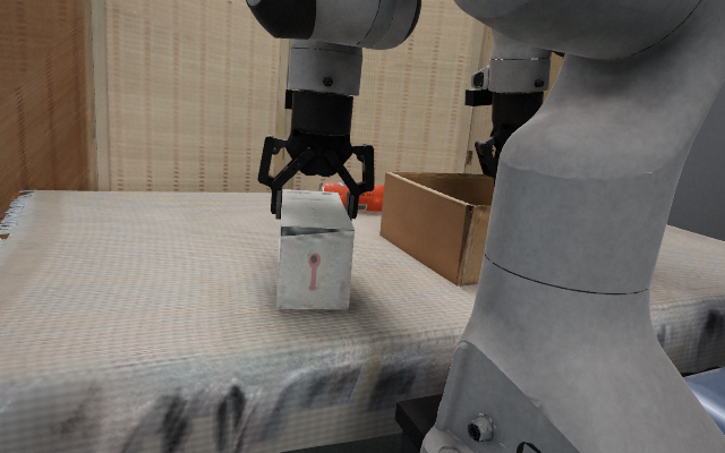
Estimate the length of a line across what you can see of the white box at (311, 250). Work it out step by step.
Physical span ~ 8.5 cm
Edges: (278, 248), (353, 253)
Span in the image = sqrt((353 - 278)**2 + (253 - 248)**2) = 75 px
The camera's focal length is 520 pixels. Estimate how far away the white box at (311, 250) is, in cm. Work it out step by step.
Depth = focal length * physical span / span in the image = 520 * 8.5 / 75 = 58.9 cm
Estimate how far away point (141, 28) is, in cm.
107.2
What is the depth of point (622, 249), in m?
0.304
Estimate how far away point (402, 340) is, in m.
0.567
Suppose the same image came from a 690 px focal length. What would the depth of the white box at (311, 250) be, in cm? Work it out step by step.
Depth = focal length * physical span / span in the image = 690 * 8.5 / 75 = 78.2 cm
